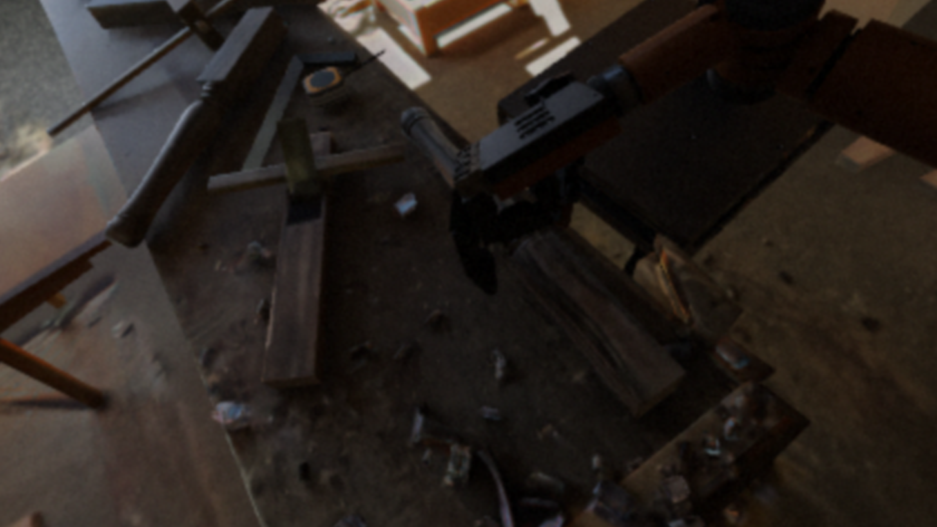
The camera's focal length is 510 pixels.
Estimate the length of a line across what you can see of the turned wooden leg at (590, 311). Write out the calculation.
Real span ≈ 7.0 cm
Edge pixels: (562, 335), (610, 294)
Span in the image = √((610 - 562)² + (335 - 294)²) = 63 px
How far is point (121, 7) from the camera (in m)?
1.072
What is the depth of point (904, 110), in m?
0.399
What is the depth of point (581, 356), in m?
0.555
